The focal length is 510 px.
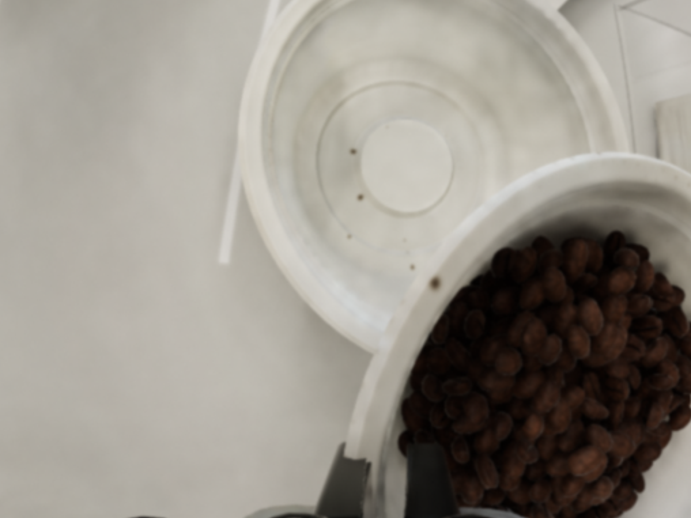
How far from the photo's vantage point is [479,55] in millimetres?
208

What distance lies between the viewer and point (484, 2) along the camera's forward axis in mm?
183

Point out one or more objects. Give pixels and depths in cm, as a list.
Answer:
- coffee beans (528, 333): 12.1 cm

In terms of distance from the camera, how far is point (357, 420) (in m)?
0.09

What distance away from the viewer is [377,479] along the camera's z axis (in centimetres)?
9.1

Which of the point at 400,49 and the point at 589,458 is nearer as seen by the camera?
the point at 589,458

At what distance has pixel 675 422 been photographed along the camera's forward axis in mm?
141

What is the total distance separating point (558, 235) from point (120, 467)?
18.4 centimetres

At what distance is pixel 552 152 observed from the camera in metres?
0.21

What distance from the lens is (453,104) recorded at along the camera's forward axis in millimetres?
224

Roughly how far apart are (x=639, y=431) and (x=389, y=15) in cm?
17.5

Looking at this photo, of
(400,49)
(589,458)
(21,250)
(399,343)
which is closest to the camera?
(399,343)

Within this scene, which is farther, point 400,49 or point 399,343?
point 400,49

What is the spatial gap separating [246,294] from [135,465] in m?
0.09

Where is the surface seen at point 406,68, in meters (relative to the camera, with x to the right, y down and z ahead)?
(0.025, -0.085, 0.216)

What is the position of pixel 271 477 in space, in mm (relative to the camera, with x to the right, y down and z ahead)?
(-33, 91, 201)

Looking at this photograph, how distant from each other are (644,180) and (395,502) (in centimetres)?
10.9

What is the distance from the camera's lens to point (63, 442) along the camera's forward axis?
178mm
